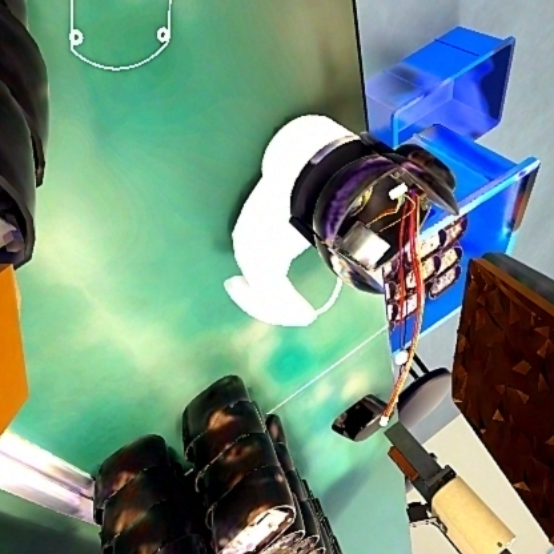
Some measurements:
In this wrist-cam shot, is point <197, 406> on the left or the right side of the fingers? Left, that's it.
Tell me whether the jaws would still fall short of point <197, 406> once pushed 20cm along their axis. Yes.
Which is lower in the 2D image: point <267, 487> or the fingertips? Point <267, 487> is lower in the 2D image.
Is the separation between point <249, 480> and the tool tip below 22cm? No.
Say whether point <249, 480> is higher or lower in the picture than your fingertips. Point <249, 480> is lower in the picture.
